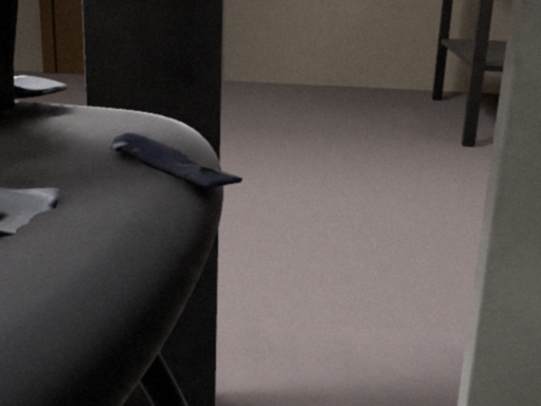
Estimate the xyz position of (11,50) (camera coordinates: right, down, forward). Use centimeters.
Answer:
(-14.6, -8.6, 40.4)

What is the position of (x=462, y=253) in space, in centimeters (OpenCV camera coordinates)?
(41.5, 10.9, 160.0)

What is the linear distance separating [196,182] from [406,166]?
6.573 feet

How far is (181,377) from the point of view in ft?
2.84

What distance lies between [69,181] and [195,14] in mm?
454

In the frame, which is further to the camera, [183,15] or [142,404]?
[142,404]

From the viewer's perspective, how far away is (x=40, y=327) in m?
0.20

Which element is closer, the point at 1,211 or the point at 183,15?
the point at 1,211

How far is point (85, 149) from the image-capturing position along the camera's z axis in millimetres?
374

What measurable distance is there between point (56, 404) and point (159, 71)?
0.59m

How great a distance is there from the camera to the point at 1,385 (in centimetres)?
17.8

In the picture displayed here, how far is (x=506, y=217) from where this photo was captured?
0.66 metres

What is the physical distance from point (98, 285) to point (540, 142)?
50.3 centimetres

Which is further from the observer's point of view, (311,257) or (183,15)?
(311,257)

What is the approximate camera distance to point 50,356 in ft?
0.63

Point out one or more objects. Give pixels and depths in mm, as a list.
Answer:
- blue fabric scrap (147, 151): 352 mm

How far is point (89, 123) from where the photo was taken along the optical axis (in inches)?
16.86

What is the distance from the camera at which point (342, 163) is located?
7.484 ft
